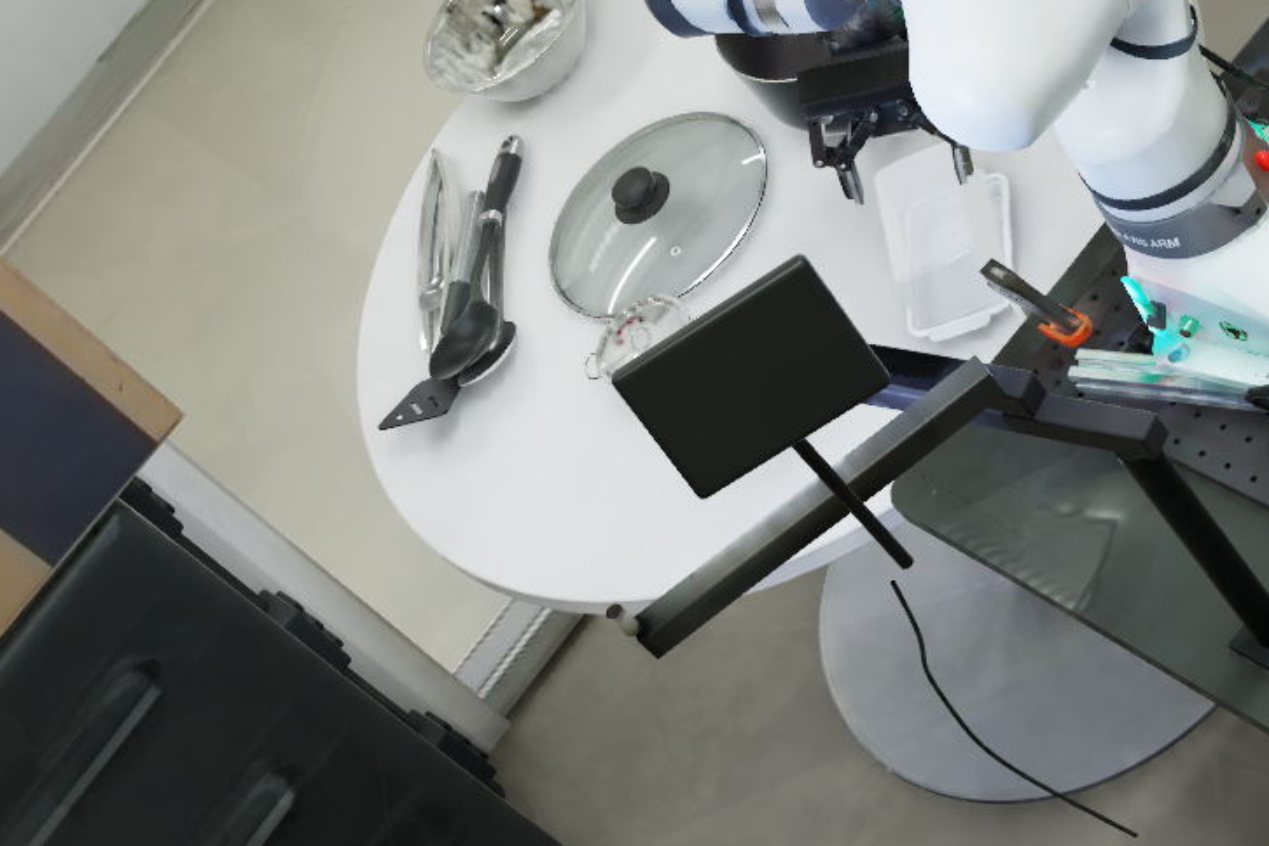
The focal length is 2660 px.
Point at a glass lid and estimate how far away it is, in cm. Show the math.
Location: (661, 224)
Endpoints: (568, 305), (747, 126)
Size in pixels = sqrt((747 - 568)^2 + (305 - 126)^2) = 253 px
Physical size ≈ 24.6 cm
Distance from the camera = focal length * physical size / size in pixels = 2660 * 24.6 / 253 = 258.6 cm
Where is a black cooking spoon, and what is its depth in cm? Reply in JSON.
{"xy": [497, 198], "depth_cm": 269.2}
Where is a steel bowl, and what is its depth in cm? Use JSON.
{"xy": [499, 30], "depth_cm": 285.8}
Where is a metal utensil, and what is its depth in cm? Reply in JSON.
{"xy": [437, 165], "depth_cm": 280.7}
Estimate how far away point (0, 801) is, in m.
2.490
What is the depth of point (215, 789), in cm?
264.4
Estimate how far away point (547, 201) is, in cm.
269.2
